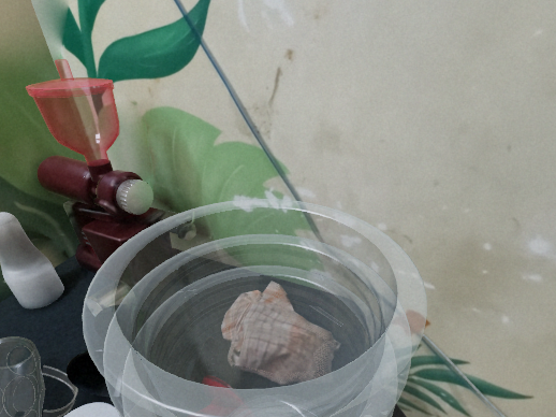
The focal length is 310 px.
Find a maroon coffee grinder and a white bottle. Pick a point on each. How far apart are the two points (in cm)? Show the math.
Maroon coffee grinder: at (102, 231), depth: about 49.1 cm
White bottle: at (28, 270), depth: about 48.8 cm
Gap in the image plane: about 13.1 cm
Depth gap = 49.1 - 48.8 = 0.3 cm
Total distance = sqrt(gap in the image plane^2 + depth gap^2) = sqrt(13.1^2 + 0.3^2) = 13.1 cm
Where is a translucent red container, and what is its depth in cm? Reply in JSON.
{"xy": [68, 80], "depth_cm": 41.1}
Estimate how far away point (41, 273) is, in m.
0.50
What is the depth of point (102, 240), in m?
0.49
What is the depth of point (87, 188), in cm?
50.0
